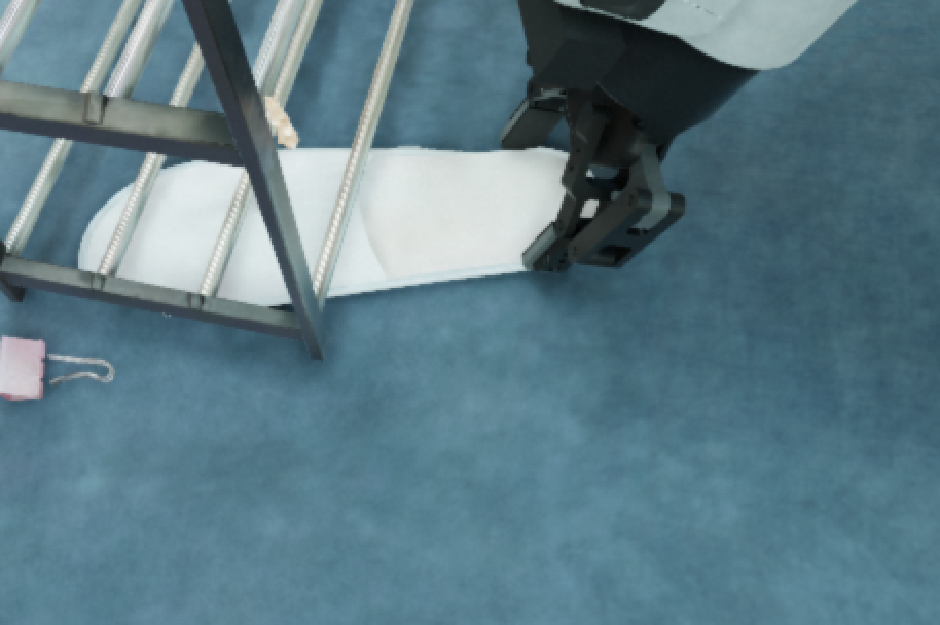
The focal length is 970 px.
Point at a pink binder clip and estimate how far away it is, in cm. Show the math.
Position in the image: (27, 371)
Opposite edges: (18, 400), (22, 339)
Apparent size = sqrt((22 - 18)^2 + (400 - 339)^2) = 61 px
True size: about 3.3 cm
Depth = focal length * true size / apparent size = 970 * 3.3 / 61 = 52.5 cm
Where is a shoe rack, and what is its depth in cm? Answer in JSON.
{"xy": [256, 118], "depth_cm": 33.2}
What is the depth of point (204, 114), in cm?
34.3
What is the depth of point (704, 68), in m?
0.384
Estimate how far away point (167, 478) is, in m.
0.480
